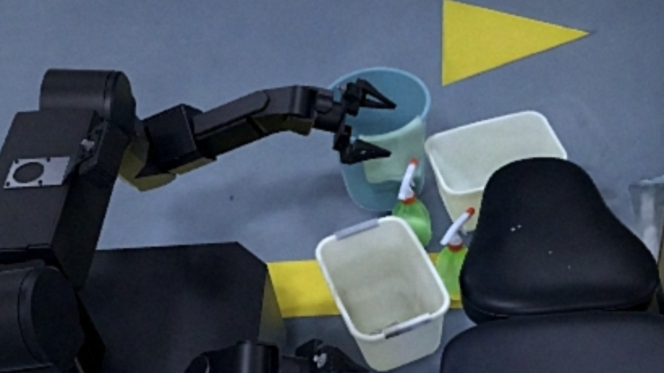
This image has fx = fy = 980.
the white tub at [361, 286] span across	0.7 feet
the white tub at [361, 286] end-to-end length	1.0 feet
camera-to-white tub at [361, 286] distance	6.4 feet
